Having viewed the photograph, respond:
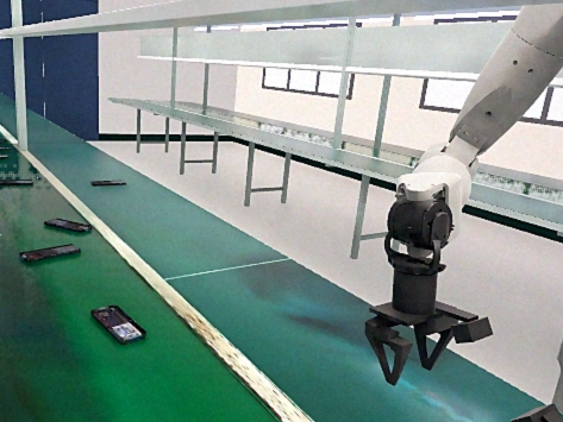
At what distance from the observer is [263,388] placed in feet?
2.567

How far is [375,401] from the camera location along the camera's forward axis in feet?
2.579

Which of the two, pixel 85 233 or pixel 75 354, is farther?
pixel 85 233

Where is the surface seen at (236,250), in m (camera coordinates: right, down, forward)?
(-0.128, 0.111, 1.388)

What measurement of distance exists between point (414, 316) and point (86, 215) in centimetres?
120.0

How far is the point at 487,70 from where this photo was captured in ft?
3.113

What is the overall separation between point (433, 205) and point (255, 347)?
44.1 centimetres

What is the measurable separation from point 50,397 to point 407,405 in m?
0.542

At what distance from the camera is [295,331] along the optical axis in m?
0.977

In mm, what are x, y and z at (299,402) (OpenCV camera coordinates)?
(27, 295, 761)

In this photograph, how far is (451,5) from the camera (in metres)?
0.508

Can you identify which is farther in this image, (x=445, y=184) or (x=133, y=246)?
(x=133, y=246)

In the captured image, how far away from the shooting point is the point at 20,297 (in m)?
0.990

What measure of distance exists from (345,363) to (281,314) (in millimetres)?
200

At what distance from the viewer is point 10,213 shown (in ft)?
4.939

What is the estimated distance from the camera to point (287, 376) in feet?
2.704

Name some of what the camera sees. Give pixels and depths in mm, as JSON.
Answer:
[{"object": "opened phone housing", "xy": [105, 315], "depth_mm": 942}]
